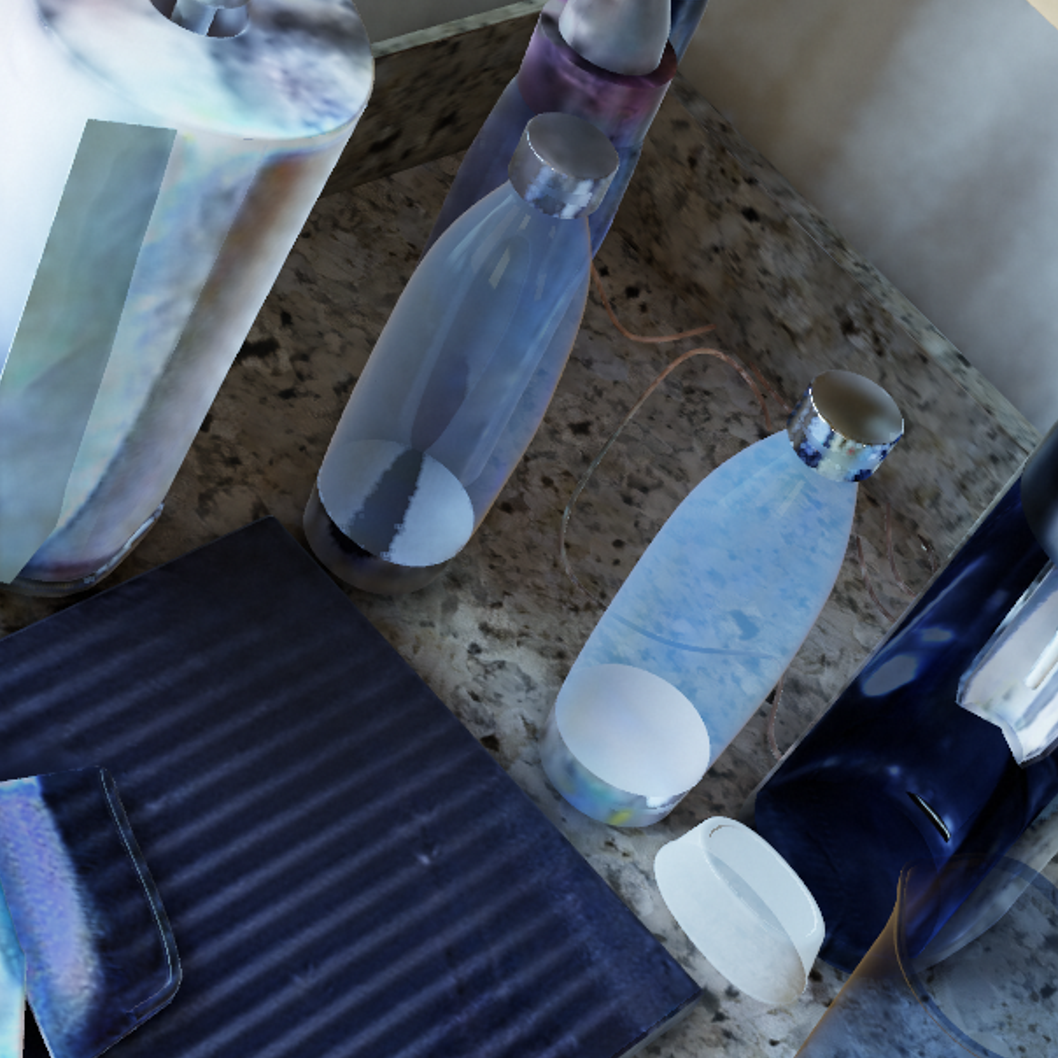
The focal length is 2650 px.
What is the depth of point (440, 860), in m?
1.200
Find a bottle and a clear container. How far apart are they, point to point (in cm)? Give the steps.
Bottle: at (740, 526), depth ~ 114.7 cm
Clear container: at (1018, 1018), depth ~ 115.9 cm
Offset across the image ~ 24.7 cm
Depth offset = 115.9 - 114.7 = 1.2 cm
Total distance = sqrt(offset across the image**2 + depth offset**2) = sqrt(24.7**2 + 1.2**2) = 24.7 cm
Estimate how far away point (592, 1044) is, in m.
1.175
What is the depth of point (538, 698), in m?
1.315
